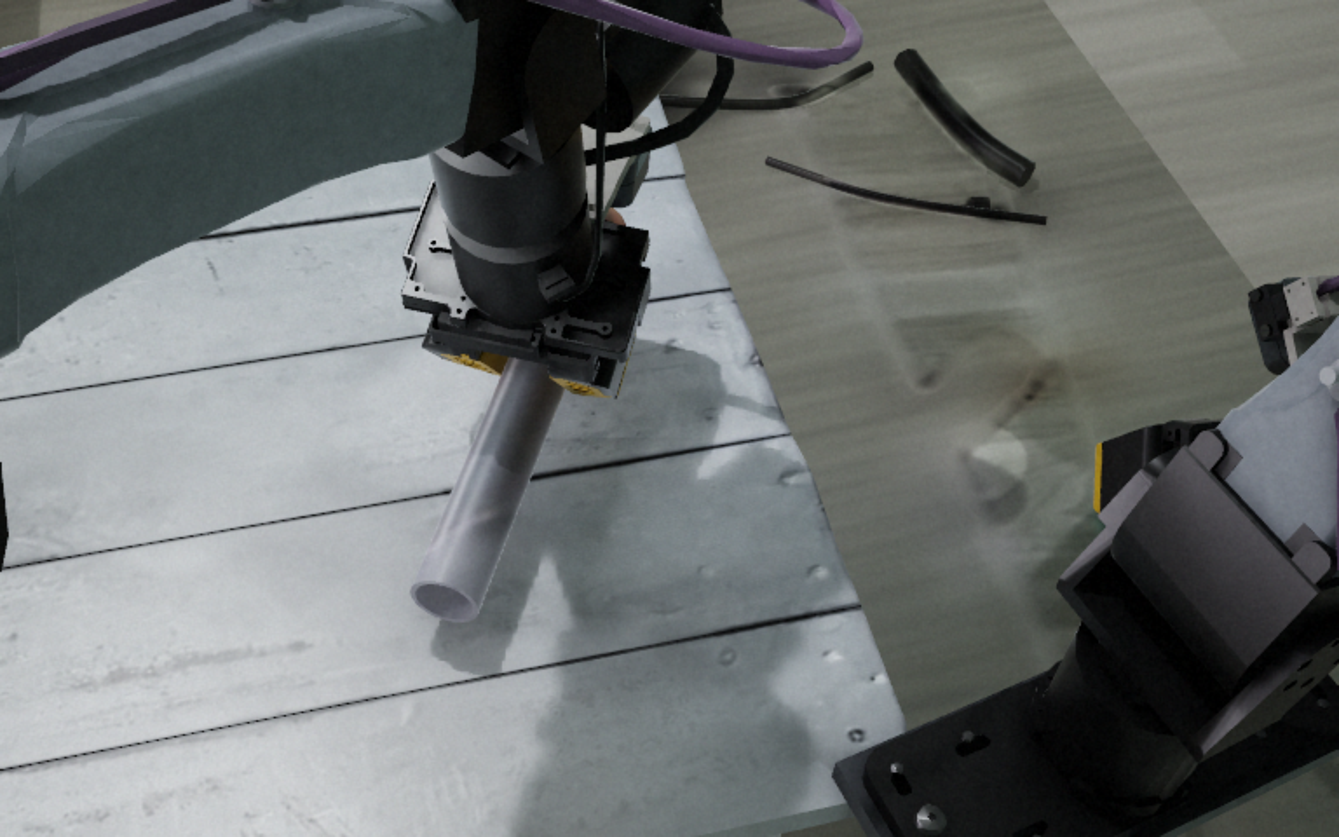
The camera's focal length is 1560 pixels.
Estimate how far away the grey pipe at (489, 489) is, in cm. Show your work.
Actual span ≈ 2.9 cm
Opposite edges: (458, 477), (521, 503)
Apparent span = √((521 − 458)² + (503 − 477)²) = 68 px
Depth = focal length × actual span / apparent span = 1560 × 2.9 / 68 = 66.5 cm
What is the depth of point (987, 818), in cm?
59.6
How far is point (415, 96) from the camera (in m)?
0.457
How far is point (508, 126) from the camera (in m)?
0.504
